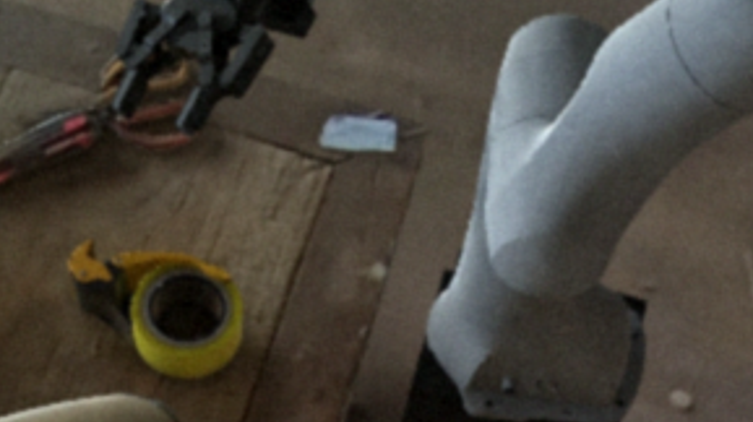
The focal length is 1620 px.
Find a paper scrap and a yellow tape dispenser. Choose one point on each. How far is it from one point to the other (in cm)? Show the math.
Paper scrap: pixel (345, 136), depth ≈ 174.9 cm
Yellow tape dispenser: pixel (165, 285), depth ≈ 159.8 cm
Difference in the image plane ≈ 24.2 cm
Depth difference = 174.9 − 159.8 = 15.1 cm
Straight-line distance = √(difference in the image plane² + depth difference²) = √(24.2² + 15.1²) = 28.5 cm
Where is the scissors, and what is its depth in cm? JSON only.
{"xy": [157, 141], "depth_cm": 171.0}
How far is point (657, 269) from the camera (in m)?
2.494
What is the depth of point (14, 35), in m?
1.769
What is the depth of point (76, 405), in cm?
137.0
